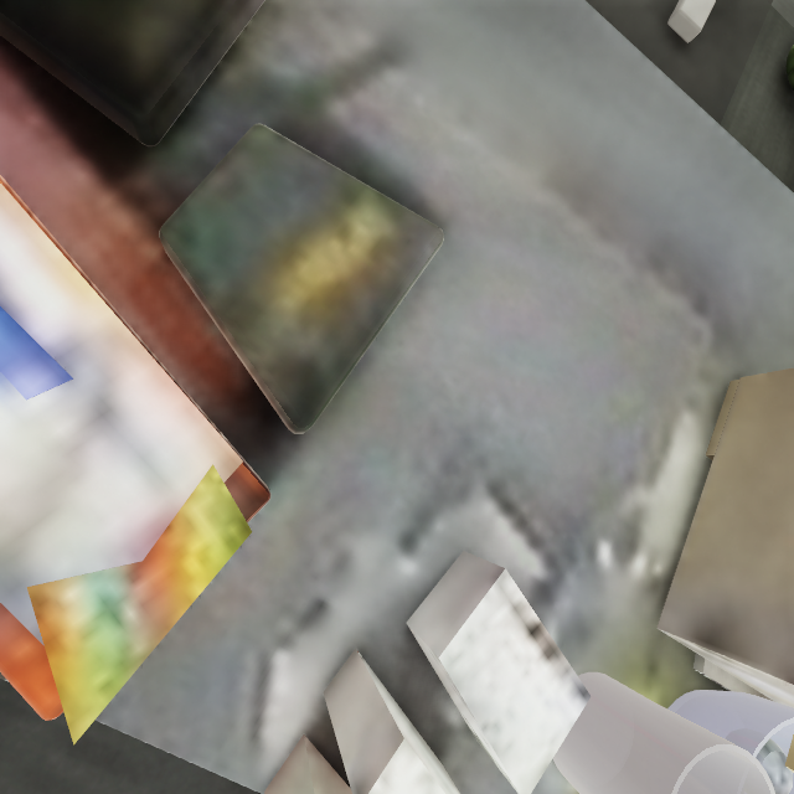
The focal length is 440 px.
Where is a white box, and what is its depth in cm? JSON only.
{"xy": [474, 645], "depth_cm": 23.7}
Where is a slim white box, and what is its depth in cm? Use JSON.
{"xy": [365, 707], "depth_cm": 21.8}
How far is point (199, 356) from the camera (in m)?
0.27
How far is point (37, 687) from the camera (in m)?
0.18
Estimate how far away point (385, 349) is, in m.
0.31
